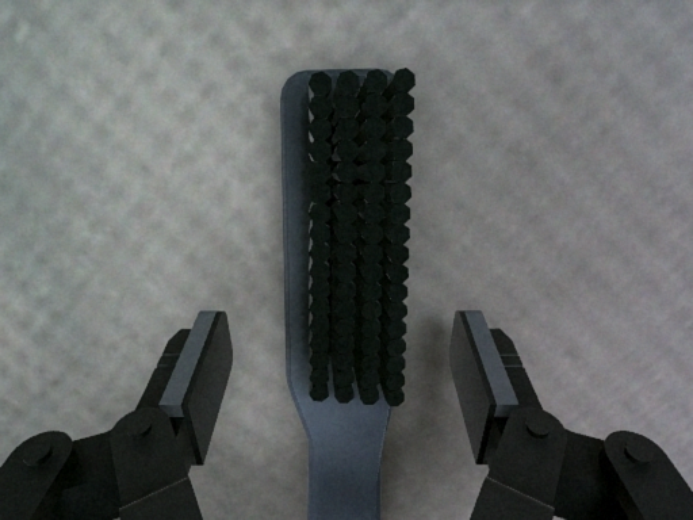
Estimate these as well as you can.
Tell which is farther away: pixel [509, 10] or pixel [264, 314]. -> Pixel [264, 314].
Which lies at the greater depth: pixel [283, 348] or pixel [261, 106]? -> Pixel [283, 348].
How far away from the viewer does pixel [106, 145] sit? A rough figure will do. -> 15 cm.
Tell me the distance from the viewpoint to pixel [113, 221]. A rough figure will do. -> 16 cm.
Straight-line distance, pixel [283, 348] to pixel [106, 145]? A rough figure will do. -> 9 cm.
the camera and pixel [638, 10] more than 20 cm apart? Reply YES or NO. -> NO.
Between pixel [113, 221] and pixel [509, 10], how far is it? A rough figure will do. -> 14 cm.
